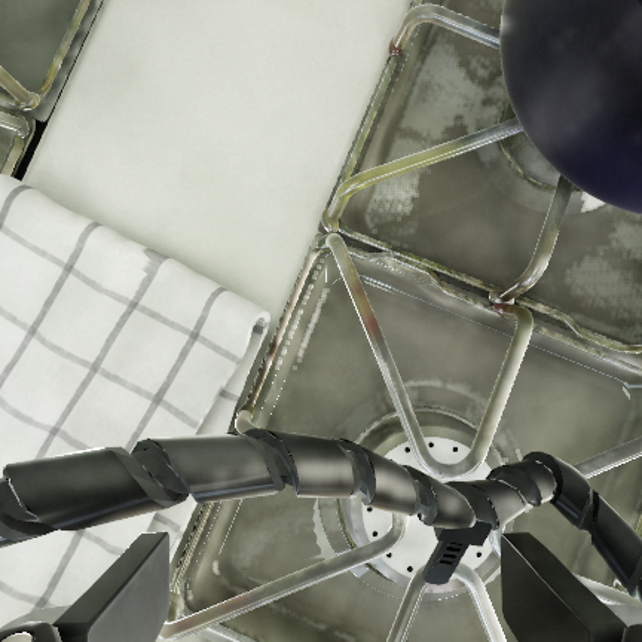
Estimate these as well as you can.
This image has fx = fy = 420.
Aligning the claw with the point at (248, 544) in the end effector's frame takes 1.9 inches to the left and 2.4 inches down.
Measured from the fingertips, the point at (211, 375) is 4.4 inches away.
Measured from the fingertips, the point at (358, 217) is 7.3 inches away.
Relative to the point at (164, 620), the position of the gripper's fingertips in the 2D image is higher.
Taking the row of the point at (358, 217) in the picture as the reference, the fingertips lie below it.
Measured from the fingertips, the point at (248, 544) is 5.8 inches away.
